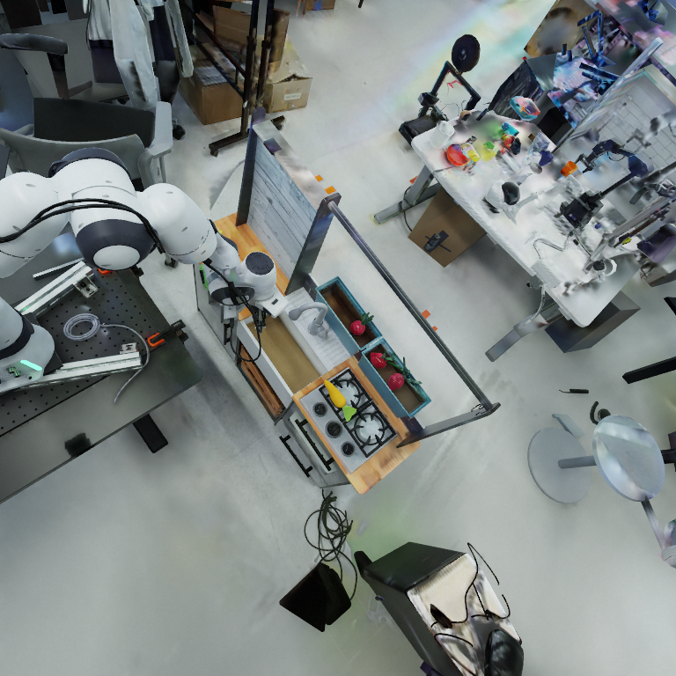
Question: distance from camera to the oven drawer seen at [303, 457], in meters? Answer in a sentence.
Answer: The camera is 1.74 metres from the oven drawer seen at [303, 457].

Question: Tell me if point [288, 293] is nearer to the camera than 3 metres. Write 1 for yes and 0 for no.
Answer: 1

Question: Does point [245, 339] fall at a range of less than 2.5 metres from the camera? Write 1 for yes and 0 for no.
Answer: 1

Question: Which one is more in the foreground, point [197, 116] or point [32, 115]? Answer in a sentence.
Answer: Point [32, 115] is nearer the lens.

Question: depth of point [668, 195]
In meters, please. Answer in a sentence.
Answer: The camera is 1.73 metres from point [668, 195].

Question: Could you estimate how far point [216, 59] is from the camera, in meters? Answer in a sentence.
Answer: That's 2.33 metres.

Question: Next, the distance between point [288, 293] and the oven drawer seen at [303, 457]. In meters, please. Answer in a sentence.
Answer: It's about 0.71 metres.

